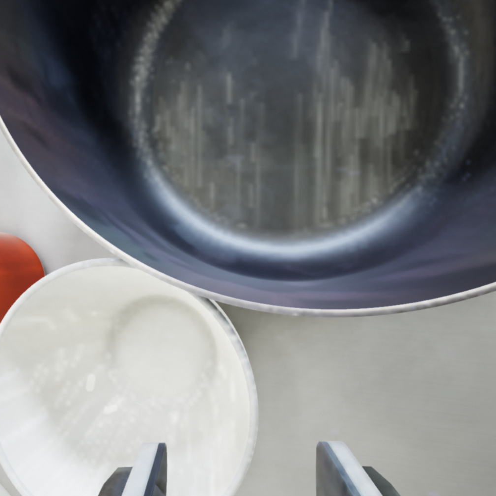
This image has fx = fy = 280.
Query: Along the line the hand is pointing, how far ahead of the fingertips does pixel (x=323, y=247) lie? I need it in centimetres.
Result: 9.6 centimetres
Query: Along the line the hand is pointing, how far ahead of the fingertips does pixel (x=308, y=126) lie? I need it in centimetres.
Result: 10.2 centimetres
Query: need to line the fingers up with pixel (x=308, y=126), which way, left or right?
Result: Right
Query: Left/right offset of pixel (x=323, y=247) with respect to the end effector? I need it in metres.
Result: Right by 0.061 metres
